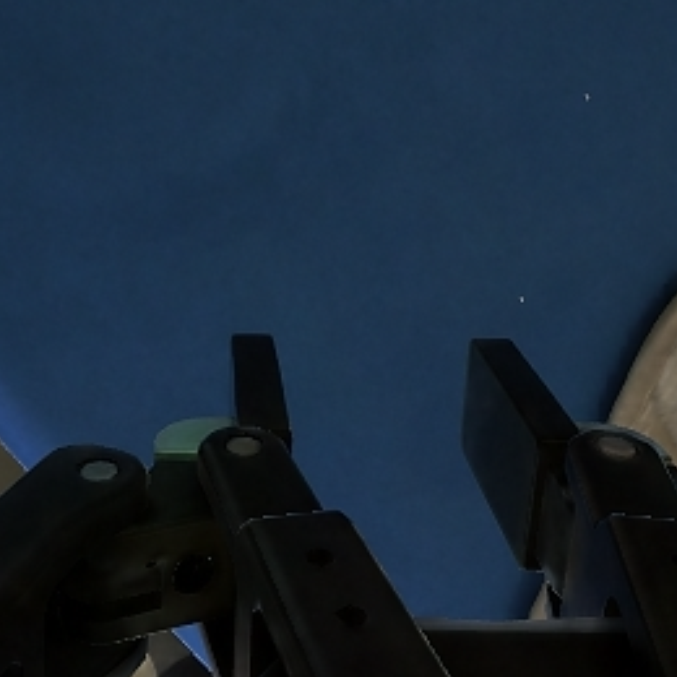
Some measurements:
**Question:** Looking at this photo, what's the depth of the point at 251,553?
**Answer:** 10.2cm

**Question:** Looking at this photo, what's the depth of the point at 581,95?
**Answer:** 30.1cm

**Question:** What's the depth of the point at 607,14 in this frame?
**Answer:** 29.3cm

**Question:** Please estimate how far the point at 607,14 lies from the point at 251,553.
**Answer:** 24.1cm

